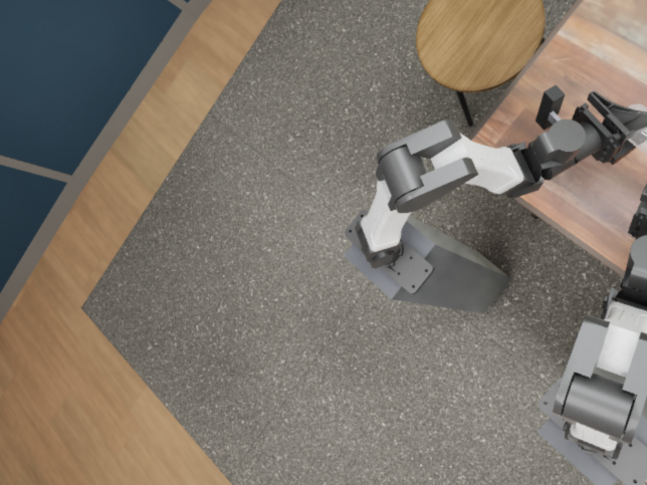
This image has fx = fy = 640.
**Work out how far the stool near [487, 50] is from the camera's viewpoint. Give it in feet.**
5.4 feet.

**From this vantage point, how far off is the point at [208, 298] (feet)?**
8.1 feet.

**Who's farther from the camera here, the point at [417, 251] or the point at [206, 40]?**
The point at [206, 40].

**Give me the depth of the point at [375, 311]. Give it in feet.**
7.1 feet.

